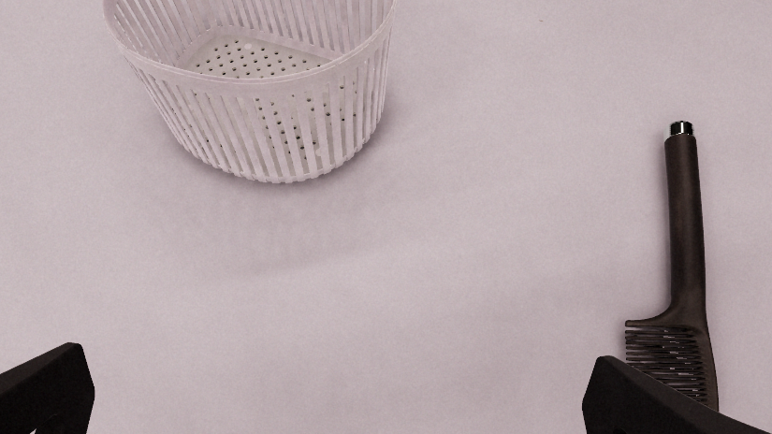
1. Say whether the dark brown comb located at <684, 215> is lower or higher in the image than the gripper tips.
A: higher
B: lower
A
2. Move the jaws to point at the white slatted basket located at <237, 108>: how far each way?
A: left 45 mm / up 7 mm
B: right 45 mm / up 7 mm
A
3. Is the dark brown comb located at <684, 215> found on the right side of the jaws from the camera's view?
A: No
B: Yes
B
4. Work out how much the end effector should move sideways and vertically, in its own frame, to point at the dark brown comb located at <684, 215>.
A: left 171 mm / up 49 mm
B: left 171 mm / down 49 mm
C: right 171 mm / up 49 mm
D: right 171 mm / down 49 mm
D
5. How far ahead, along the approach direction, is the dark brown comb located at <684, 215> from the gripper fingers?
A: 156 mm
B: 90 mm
A
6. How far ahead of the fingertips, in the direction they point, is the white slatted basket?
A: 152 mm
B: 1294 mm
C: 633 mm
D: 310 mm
A
